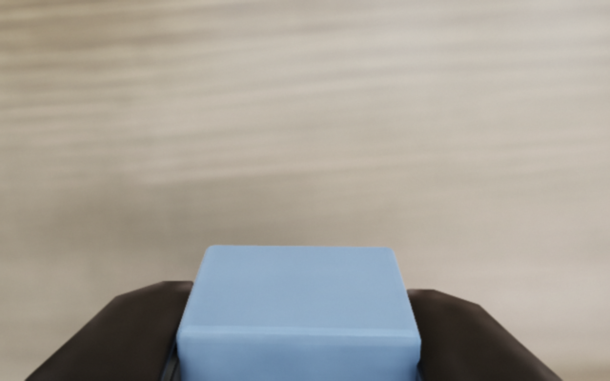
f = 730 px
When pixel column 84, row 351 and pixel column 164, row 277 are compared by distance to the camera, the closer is pixel column 84, row 351.
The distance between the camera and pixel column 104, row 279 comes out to 0.163 m.
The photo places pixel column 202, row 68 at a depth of 0.149 m.
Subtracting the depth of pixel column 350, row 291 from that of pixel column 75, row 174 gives 0.059 m.
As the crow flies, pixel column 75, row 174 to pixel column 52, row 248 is 0.018 m.
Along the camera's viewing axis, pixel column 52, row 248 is 0.161 m out.
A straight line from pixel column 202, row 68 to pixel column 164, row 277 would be 0.048 m long.
